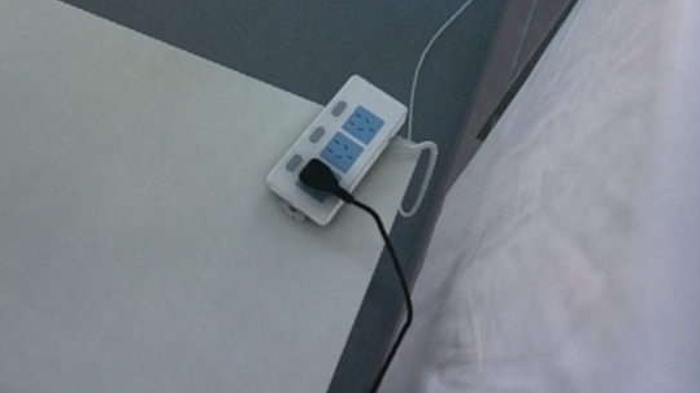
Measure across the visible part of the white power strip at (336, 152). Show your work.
Real size ≈ 8.2 cm
Endpoints: (306, 129), (364, 173)
Apparent size = sqrt((364 - 306)^2 + (173 - 129)^2) = 73 px
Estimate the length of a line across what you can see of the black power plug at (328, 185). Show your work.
Real size ≈ 6.1 cm
Endpoints: (303, 167), (351, 201)
Apparent size = sqrt((351 - 303)^2 + (201 - 167)^2) = 59 px
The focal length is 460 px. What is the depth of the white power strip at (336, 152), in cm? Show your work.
Depth = focal length * real size / apparent size = 460 * 8.2 / 73 = 51.7 cm
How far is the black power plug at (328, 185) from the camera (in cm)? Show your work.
Depth = focal length * real size / apparent size = 460 * 6.1 / 59 = 47.6 cm
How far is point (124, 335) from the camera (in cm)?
44.8
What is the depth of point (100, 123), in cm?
52.8
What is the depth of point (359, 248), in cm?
50.0
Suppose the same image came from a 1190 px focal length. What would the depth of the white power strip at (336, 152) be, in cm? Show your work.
Depth = focal length * real size / apparent size = 1190 * 8.2 / 73 = 133.7 cm
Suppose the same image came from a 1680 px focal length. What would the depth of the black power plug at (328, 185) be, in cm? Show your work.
Depth = focal length * real size / apparent size = 1680 * 6.1 / 59 = 173.7 cm
